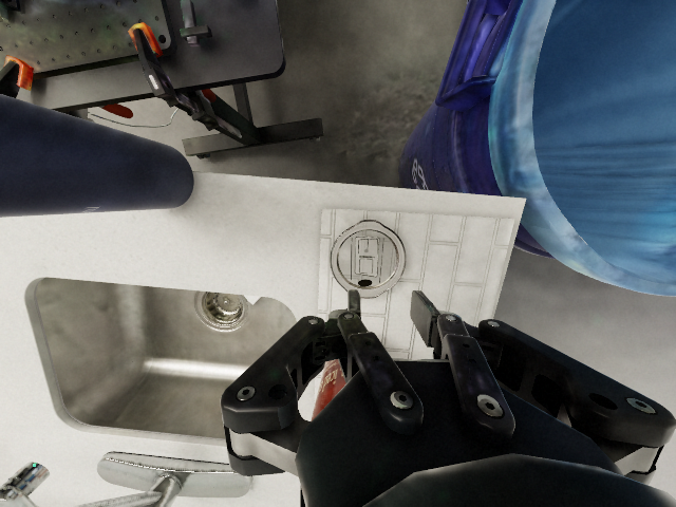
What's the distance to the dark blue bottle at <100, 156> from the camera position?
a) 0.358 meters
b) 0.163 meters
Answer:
b
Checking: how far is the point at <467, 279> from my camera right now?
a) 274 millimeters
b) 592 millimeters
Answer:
a
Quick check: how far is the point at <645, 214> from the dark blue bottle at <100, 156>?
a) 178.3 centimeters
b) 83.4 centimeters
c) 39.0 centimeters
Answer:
b
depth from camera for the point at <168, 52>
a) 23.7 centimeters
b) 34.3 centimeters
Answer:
b
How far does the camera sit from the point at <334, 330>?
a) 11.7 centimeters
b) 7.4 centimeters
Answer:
a
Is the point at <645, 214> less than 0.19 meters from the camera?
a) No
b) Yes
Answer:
a
